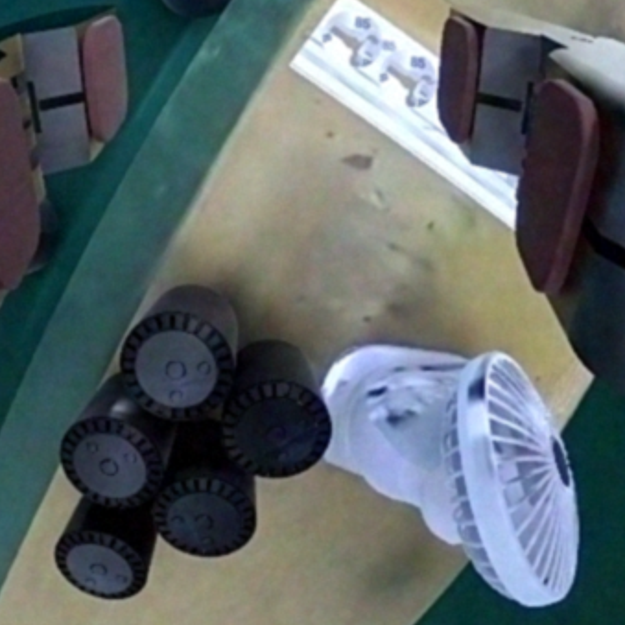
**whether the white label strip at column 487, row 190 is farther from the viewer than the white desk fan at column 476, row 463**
yes

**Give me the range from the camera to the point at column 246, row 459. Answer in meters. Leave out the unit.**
0.289

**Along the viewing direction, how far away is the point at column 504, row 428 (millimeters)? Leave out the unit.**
258

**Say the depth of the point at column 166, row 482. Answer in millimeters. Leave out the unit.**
295

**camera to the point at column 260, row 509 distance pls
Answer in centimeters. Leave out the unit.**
39.0

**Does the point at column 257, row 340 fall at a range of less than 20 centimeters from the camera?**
no

